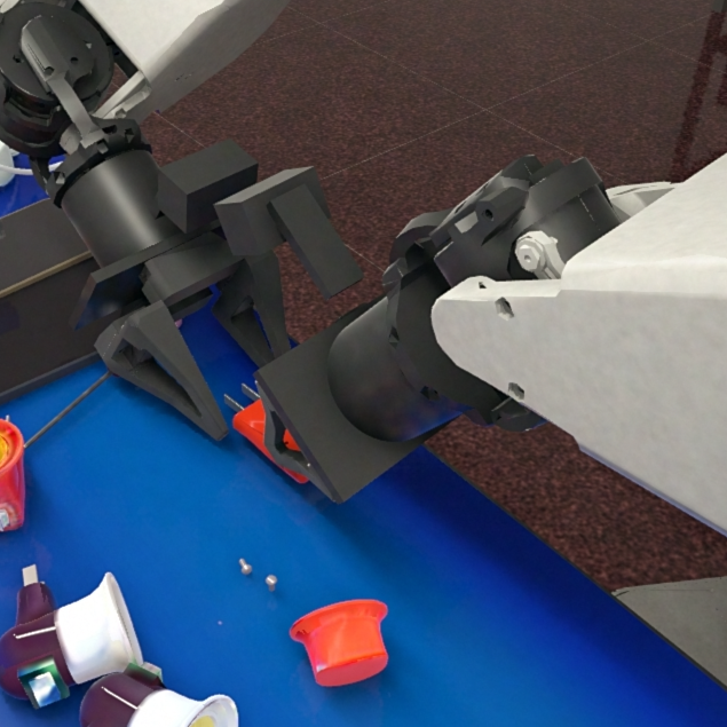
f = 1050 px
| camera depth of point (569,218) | 34 centimetres |
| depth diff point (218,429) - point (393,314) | 15 centimetres |
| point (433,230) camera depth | 37 centimetres |
